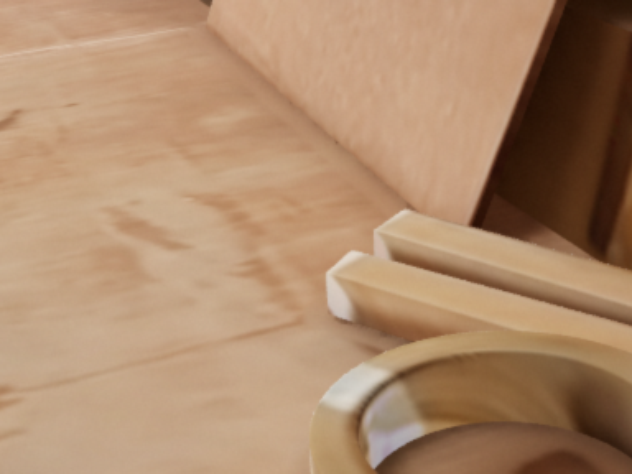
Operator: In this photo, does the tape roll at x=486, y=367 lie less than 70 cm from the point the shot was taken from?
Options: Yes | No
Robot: Yes
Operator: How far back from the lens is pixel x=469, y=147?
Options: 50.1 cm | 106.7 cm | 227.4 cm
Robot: 50.1 cm
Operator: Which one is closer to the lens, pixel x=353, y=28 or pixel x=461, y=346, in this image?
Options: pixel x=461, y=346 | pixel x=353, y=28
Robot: pixel x=461, y=346
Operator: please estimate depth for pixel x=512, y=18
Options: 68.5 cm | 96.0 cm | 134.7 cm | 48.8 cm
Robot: 48.8 cm
